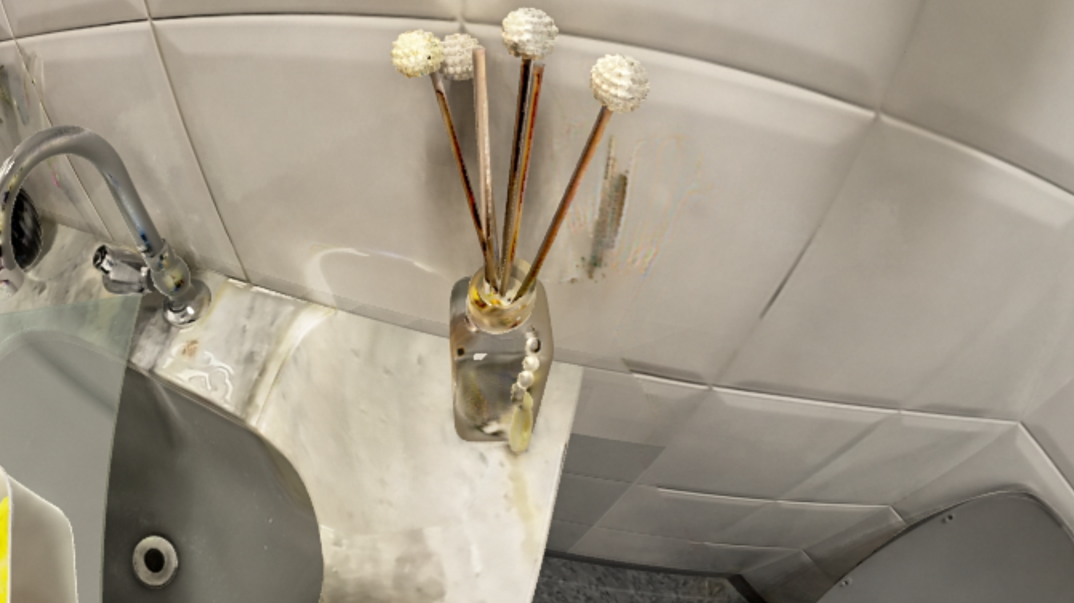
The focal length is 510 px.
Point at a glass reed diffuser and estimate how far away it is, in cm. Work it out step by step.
Location: (490, 378)
Opposite edges: (449, 354), (553, 354)
Size in pixels = 553 - 449 = 104 px
Real size ≈ 5.6 cm
Depth = focal length · real size / size in pixels = 510 · 5.6 / 104 = 27.5 cm
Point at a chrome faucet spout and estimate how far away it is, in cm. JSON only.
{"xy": [173, 280], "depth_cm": 37.3}
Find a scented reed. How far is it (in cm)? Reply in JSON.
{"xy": [524, 157], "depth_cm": 21.6}
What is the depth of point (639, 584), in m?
0.910
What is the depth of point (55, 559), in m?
0.211
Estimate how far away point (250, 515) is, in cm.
41.1
